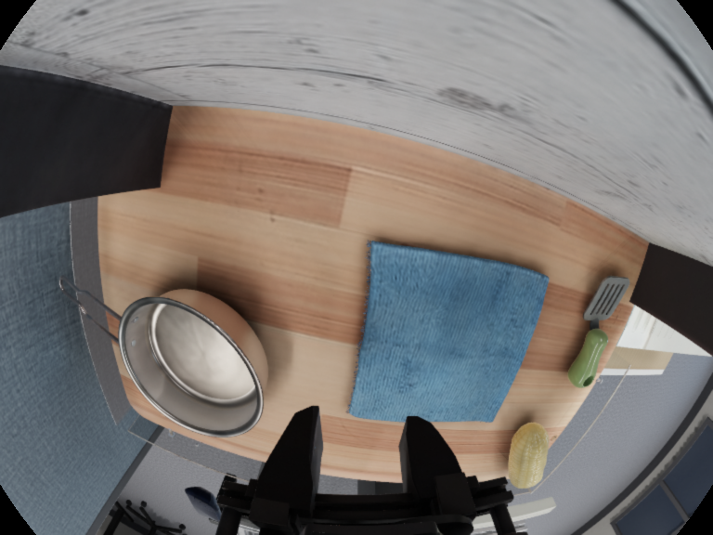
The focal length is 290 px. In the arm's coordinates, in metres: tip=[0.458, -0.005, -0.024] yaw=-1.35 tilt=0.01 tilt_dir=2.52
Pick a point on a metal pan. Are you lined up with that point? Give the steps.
Metal pan: pixel (165, 355)
Going straight down, the gripper lands at: (362, 370)
Gap right in the image ≈ -0.134 m
Gap up in the image ≈ -0.005 m (measured in the arm's xy plane; from this camera angle, the point appears above the landing spot)
Image right, in the arm's axes = (cos(yaw), sin(yaw)) = (cos(-1.35), sin(-1.35)) = (0.219, -0.976)
Image up, in the arm's axes = (-sin(yaw), cos(yaw)) = (0.976, 0.219)
Move = gap right × image right + gap up × image up = -0.134 × (0.219, -0.976) + (-0.005) × (0.976, 0.219) = (-0.034, 0.130) m
Goal = tip + move = (0.458, -0.005) + (-0.034, 0.130) = (0.424, 0.125) m
Length of the move = √((-0.034)² + 0.130²) = 0.134 m
Lined up (within 0.02 m)? 0.134 ≥ 0.02, so no
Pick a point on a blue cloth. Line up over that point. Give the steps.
Blue cloth: pixel (451, 343)
Going straight down, the gripper lands at: (362, 370)
Gap right in the image ≈ 0.049 m
Gap up in the image ≈ 0.017 m
Image right, in the arm's axes = (cos(yaw), sin(yaw)) = (cos(-1.35), sin(-1.35)) = (0.219, -0.976)
Image up, in the arm's axes = (-sin(yaw), cos(yaw)) = (0.976, 0.219)
Move = gap right × image right + gap up × image up = 0.049 × (0.219, -0.976) + 0.017 × (0.976, 0.219) = (0.027, -0.044) m
Goal = tip + move = (0.458, -0.005) + (0.027, -0.044) = (0.485, -0.049) m
Length of the move = √(0.027² + (-0.044)²) = 0.052 m
Lined up before moving (within 0.02 m)? 0.052 ≥ 0.02, so no
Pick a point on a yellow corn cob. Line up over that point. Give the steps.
Yellow corn cob: pixel (528, 459)
Going straight down, the gripper lands at: (362, 370)
Gap right in the image ≈ 0.125 m
Gap up in the image ≈ -0.081 m
Image right, in the arm's axes = (cos(yaw), sin(yaw)) = (cos(-1.35), sin(-1.35)) = (0.219, -0.976)
Image up, in the arm's axes = (-sin(yaw), cos(yaw)) = (0.976, 0.219)
Move = gap right × image right + gap up × image up = 0.125 × (0.219, -0.976) + (-0.081) × (0.976, 0.219) = (-0.052, -0.140) m
Goal = tip + move = (0.458, -0.005) + (-0.052, -0.140) = (0.406, -0.145) m
Length of the move = √((-0.052)² + (-0.140)²) = 0.149 m
Lined up before moving (within 0.02 m)? 0.149 ≥ 0.02, so no
